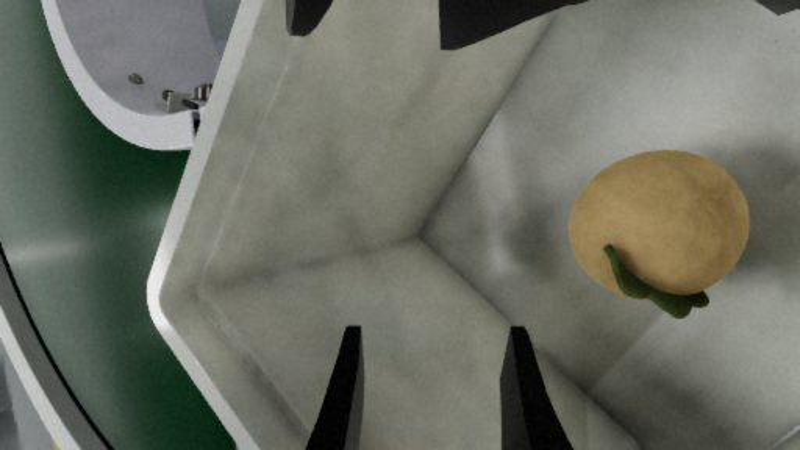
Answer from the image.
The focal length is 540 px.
(1) Would the tool's pointing direction hit within 2 in of the tan plush toy at (616,236)? (yes/no)
Solution: no
(2) Would the tool's pointing direction hit within 2 in of point (505,186)? (yes/no)
Solution: no
(3) Would the tool's pointing direction hit within 1.9 in of point (261,174)? (yes/no)
Solution: no
(4) gripper pushed 8.6 in where it points... still short of the tan plush toy at (616,236)? (yes/no)
Solution: no
(5) What forward distance along the gripper's axis separates the fingertips from point (505,186)?
Solution: 9.6 in
